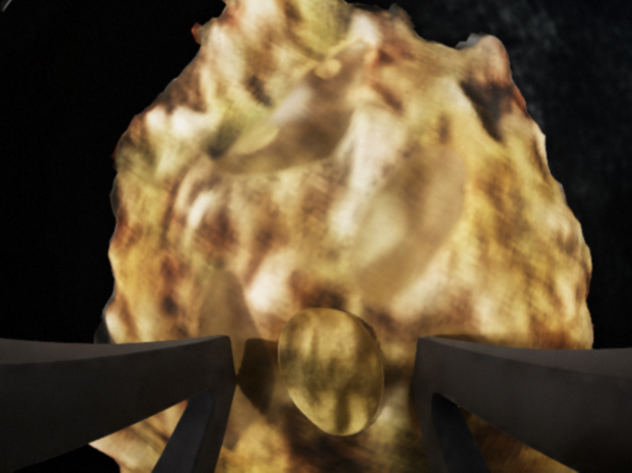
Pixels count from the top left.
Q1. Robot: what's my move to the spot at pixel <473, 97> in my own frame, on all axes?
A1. Right by 4.5 centimeters, up by 6.9 centimeters, forward by 2.3 centimeters

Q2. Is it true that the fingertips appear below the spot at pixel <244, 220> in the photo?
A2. Yes

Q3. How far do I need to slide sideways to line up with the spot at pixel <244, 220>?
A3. Left by 2.0 centimeters

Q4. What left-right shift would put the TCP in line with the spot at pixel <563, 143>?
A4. Right by 8.5 centimeters

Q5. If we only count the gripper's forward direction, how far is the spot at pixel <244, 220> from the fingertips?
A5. ~1.2 centimeters

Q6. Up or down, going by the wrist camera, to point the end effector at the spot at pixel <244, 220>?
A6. Up

